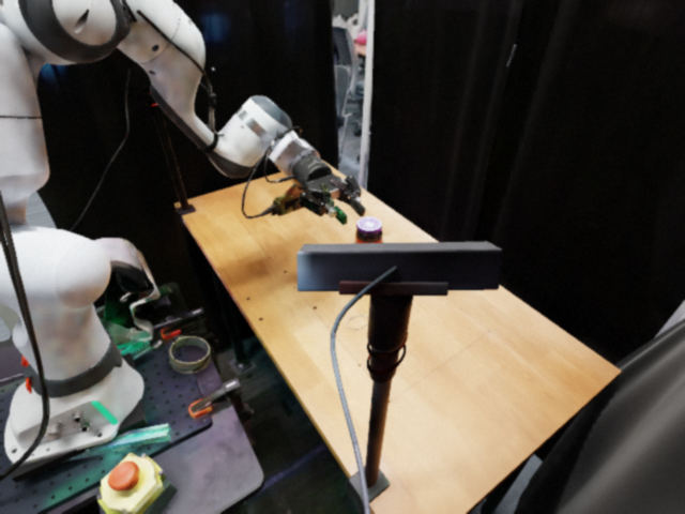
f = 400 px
Q: distance camera the round tape roll located at column 198, row 366
Use centimeters. Round it.
A: 84 cm
Q: which is deeper the stop button located at column 131, row 493 or the spot at column 634, row 201
A: the spot at column 634, row 201
Q: Between the stop button located at column 131, row 493 and the round tape roll located at column 198, row 366, what's the distance (centimeters)? Round it.
A: 26 cm
